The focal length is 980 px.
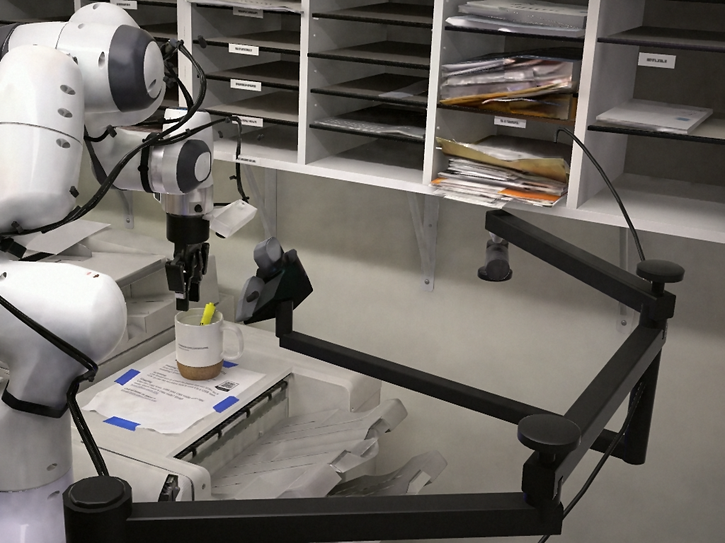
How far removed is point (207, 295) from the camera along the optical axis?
6.879ft

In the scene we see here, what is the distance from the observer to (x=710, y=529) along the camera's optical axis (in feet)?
6.270

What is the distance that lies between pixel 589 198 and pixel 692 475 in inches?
25.73

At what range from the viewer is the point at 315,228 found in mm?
2149

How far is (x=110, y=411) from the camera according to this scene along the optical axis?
1691 millimetres

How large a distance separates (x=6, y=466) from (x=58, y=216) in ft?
0.910

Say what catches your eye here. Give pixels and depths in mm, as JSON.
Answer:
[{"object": "white mug", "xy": [204, 358], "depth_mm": 1791}, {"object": "white paper", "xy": [141, 410], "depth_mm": 1699}, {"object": "envelope", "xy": [542, 109], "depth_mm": 1521}]

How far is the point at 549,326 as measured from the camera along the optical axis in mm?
1952

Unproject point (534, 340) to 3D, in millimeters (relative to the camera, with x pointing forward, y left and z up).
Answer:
(1975, -348, -139)

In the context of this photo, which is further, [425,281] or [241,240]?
[241,240]

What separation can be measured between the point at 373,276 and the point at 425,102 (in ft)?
1.891

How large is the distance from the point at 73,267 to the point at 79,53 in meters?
0.273

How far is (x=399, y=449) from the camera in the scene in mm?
2206

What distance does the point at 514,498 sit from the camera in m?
0.594

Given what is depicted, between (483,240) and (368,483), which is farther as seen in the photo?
(483,240)

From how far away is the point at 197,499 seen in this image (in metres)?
1.519

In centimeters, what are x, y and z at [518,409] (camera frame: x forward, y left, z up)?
(87.7, -14.0, -12.3)

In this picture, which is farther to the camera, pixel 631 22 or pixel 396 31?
pixel 396 31
